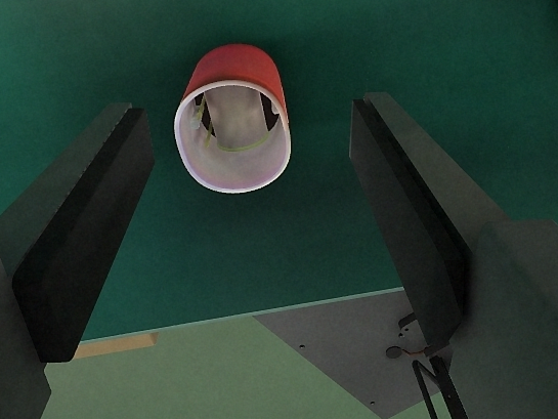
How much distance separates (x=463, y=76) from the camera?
133mm

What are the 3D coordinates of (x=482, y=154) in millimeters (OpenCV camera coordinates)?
(70, -20, 150)

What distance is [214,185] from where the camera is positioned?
0.363 ft

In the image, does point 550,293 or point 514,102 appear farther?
point 514,102

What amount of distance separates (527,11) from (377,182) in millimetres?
97

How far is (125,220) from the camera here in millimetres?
68

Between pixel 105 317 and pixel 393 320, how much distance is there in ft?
2.14

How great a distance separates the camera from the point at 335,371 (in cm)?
83.7

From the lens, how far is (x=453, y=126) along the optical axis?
0.14m

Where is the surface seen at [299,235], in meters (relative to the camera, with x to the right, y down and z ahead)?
(0.007, 0.008, 0.166)

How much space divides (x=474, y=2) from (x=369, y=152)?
0.273 ft

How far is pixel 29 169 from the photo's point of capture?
14.5 centimetres

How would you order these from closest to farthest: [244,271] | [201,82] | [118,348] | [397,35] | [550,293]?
1. [550,293]
2. [201,82]
3. [397,35]
4. [244,271]
5. [118,348]

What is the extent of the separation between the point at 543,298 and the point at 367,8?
0.354 feet

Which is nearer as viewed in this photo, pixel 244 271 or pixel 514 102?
pixel 514 102

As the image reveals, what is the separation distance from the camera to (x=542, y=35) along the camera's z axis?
0.13 m

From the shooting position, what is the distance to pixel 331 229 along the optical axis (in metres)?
0.17
